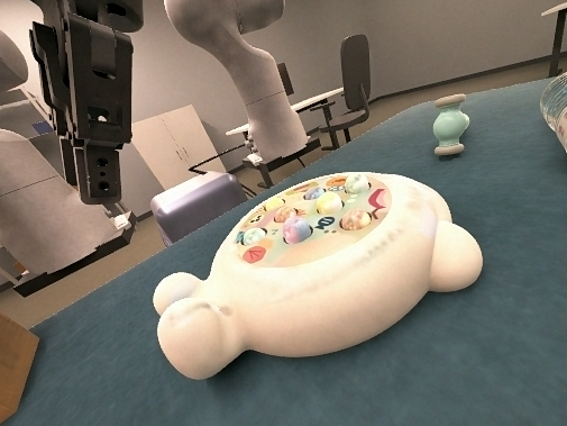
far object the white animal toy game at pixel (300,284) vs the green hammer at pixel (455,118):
The green hammer.
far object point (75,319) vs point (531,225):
Point (75,319).
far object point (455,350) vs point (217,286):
Point (217,286).
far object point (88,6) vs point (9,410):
Point (9,410).
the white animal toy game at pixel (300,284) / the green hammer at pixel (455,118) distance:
29.9 cm.
